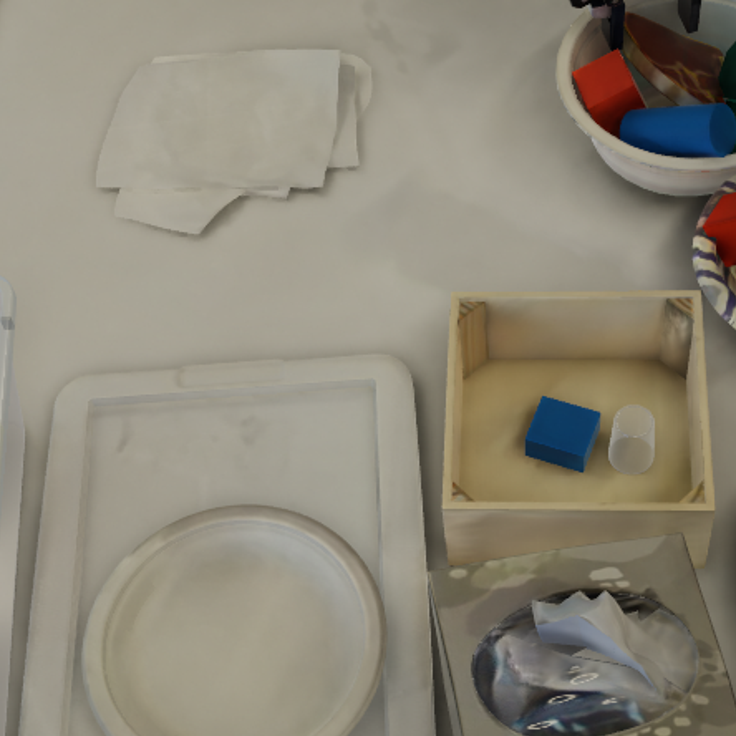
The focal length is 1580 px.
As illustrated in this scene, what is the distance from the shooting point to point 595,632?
627mm

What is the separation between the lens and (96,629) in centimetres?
79.3

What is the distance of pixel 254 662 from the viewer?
31.18 inches

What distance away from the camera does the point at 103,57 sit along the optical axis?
3.454 feet

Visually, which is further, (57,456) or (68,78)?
(68,78)

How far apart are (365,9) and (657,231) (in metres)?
0.265

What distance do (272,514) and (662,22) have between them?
399mm

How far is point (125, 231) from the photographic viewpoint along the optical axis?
3.173 ft

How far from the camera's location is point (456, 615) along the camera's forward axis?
664mm

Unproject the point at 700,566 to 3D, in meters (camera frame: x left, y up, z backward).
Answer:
(-0.168, -0.100, -0.805)

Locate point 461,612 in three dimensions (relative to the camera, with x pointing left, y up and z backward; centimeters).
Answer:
(-3.9, -10.2, -66.4)

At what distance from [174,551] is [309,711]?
0.367 ft

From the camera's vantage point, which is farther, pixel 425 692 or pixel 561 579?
pixel 425 692

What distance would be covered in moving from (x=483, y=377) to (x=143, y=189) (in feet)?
0.836

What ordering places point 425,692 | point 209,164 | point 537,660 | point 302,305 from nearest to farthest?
point 537,660 < point 425,692 < point 302,305 < point 209,164

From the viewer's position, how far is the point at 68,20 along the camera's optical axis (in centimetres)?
107.5

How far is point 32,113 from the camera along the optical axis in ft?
3.378
